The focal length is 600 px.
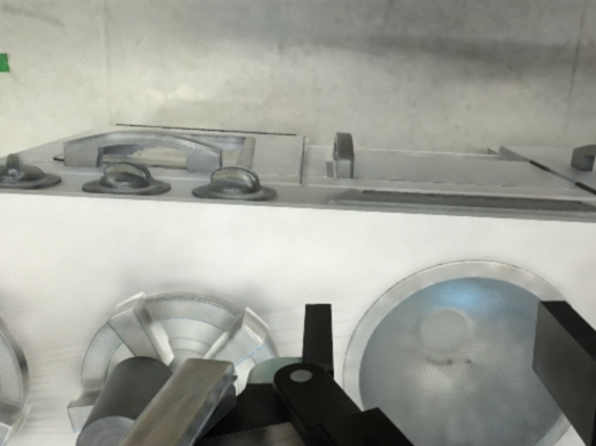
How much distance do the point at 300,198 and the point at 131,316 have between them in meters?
0.135

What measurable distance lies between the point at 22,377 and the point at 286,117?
493mm

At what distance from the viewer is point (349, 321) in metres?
0.386

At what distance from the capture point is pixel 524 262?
372mm

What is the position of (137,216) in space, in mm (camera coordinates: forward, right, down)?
(372, -98, -4)

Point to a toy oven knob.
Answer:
(121, 172)

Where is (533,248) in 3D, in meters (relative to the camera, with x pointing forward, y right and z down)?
(0.370, 0.148, 0.016)

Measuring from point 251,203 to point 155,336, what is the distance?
0.334 ft

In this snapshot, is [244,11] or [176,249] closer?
[176,249]

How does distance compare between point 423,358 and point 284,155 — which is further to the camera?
point 284,155

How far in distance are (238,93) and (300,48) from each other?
9.9 centimetres

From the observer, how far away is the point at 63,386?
1.328ft

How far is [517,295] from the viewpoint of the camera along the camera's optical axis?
0.408 meters

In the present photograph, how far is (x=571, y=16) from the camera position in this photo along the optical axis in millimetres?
750

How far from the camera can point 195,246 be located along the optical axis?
37.6cm

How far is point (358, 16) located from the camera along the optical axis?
75.9cm

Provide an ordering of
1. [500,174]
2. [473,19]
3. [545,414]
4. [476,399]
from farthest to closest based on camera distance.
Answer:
[473,19] > [500,174] > [476,399] > [545,414]

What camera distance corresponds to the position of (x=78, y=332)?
0.394m

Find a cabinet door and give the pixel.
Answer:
(474,173)
